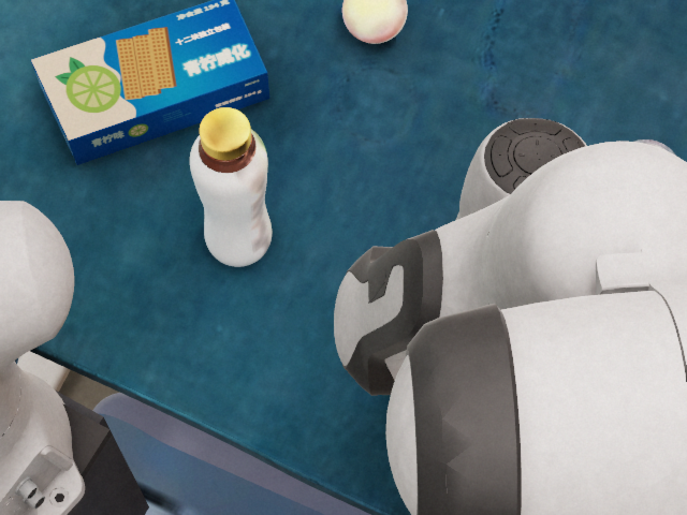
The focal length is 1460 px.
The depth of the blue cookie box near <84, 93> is 4.4 feet.
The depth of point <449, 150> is 4.5 feet.
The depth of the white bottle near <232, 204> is 4.0 feet.
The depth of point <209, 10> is 4.5 feet.
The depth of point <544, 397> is 1.8 feet.
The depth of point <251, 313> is 4.3 feet.
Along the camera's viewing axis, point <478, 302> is 2.4 feet out.
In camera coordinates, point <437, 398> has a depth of 1.8 feet.
